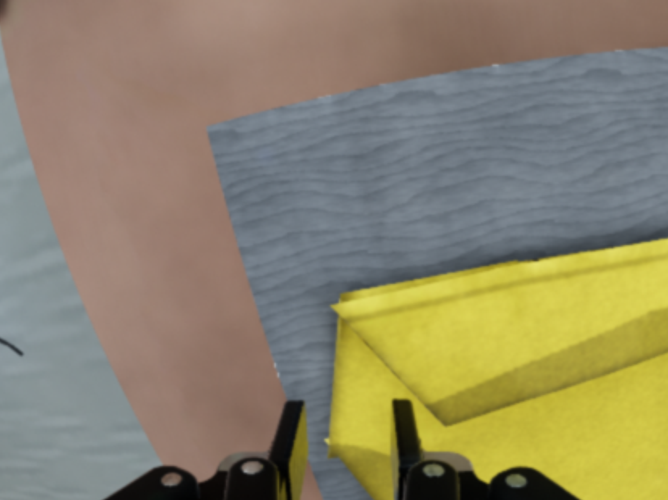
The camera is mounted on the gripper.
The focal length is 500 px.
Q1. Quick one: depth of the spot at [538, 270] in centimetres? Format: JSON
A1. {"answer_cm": 15.7}

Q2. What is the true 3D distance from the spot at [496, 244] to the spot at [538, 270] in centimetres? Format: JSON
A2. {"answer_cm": 1.7}

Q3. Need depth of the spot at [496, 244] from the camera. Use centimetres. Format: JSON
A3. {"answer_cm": 16.3}

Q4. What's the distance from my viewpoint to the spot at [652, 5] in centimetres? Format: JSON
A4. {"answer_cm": 20.7}

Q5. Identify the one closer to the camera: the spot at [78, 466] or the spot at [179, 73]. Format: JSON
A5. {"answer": "spot at [179, 73]"}

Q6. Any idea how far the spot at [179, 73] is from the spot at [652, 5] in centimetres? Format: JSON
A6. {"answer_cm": 25.2}

